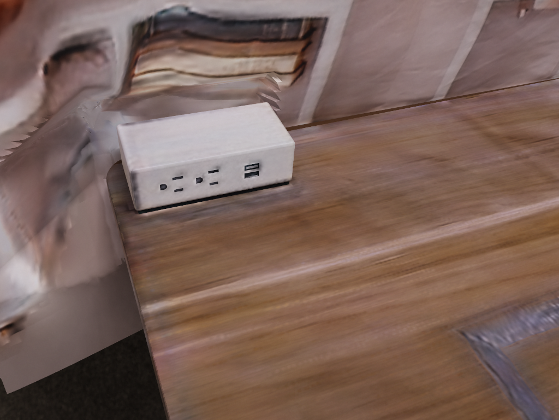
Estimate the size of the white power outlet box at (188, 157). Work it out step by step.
Actual size ≈ 14.2 cm
Edges: (123, 170), (291, 137)
Size in pixels = √((291 − 123)² + (170 − 137)²) = 171 px
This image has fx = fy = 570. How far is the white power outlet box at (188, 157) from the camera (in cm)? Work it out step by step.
Distance = focal length × actual size ÷ size in pixels = 570 × 14.2 ÷ 171 = 47.3 cm
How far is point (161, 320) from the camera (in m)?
0.40
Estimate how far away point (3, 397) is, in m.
1.26
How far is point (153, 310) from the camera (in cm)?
40.4
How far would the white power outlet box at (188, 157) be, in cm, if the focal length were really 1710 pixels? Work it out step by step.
Distance = focal length × actual size ÷ size in pixels = 1710 × 14.2 ÷ 171 = 142.0 cm
